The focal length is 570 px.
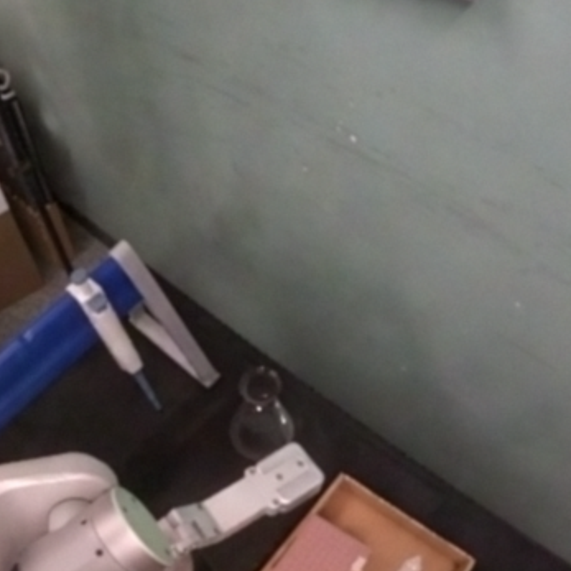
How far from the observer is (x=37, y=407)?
2.496 feet

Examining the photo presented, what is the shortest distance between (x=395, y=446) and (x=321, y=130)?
90.2 centimetres

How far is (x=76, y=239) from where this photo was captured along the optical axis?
1.916 metres

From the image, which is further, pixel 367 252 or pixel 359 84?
pixel 367 252

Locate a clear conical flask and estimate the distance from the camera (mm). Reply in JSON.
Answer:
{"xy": [270, 430], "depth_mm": 681}

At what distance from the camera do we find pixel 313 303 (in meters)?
1.219

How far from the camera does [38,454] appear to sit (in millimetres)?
718

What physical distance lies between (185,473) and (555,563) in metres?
0.506

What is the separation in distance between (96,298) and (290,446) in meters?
0.245

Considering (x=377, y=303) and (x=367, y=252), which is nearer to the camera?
(x=367, y=252)

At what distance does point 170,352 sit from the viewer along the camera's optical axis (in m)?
0.806

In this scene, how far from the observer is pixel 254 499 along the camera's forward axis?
407 millimetres

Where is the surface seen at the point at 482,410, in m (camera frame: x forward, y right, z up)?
(1.054, 0.384, -0.245)

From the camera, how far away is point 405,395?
3.997 feet

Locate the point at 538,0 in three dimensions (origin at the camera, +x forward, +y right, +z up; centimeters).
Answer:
(49.1, 26.1, 28.2)

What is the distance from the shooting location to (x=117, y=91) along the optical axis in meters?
1.169

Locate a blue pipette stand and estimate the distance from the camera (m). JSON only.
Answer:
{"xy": [51, 338], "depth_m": 0.547}

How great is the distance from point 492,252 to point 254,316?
801 mm
